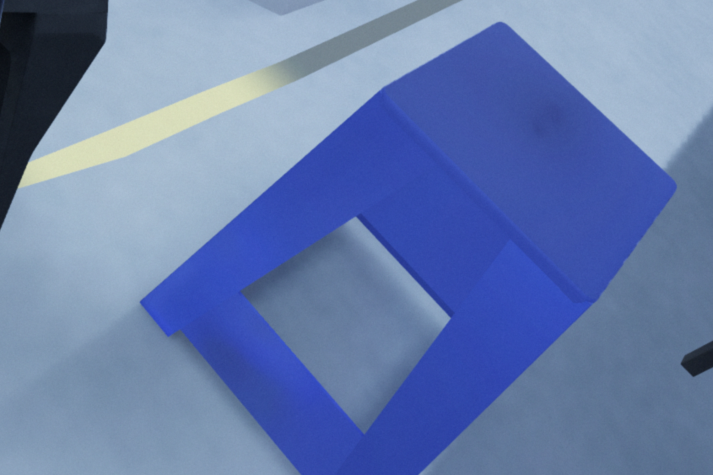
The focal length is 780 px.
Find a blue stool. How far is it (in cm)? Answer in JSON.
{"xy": [515, 197], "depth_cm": 69.2}
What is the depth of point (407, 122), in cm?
70.0
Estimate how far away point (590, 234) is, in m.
0.704
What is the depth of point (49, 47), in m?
0.191
